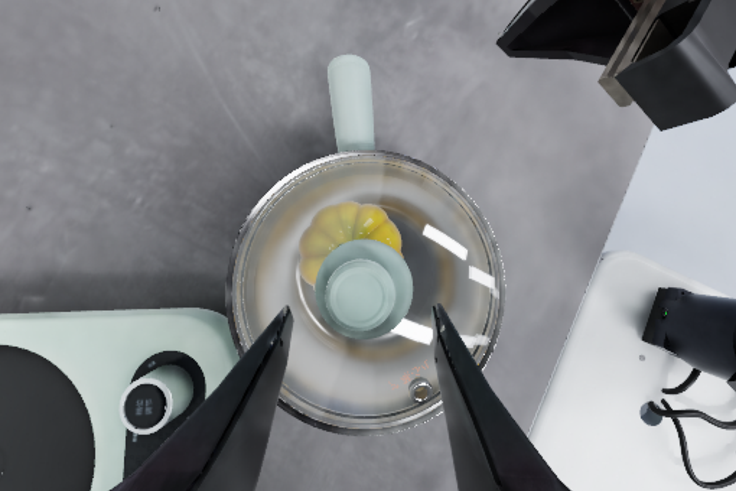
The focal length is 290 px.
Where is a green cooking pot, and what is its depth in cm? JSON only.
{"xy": [347, 110], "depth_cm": 19.9}
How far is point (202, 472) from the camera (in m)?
0.068
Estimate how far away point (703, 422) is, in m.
0.240
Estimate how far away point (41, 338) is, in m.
0.198
